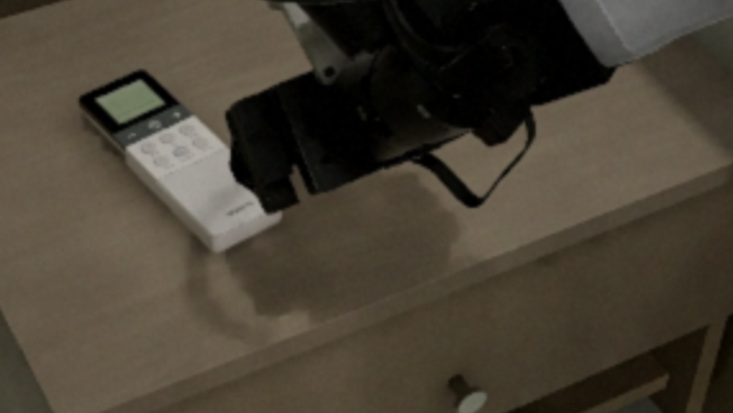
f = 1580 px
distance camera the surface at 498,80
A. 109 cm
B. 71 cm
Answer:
B. 71 cm
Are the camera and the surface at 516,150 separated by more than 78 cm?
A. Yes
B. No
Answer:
A. Yes
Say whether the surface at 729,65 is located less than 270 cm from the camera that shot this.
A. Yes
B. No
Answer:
A. Yes
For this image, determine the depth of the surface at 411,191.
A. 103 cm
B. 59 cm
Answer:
A. 103 cm
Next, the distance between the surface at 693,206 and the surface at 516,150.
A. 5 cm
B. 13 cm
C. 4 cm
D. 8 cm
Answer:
B. 13 cm
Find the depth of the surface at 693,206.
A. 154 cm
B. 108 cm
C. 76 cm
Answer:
B. 108 cm
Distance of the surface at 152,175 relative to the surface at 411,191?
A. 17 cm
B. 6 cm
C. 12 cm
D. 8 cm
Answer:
A. 17 cm
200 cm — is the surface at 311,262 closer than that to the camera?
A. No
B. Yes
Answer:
B. Yes
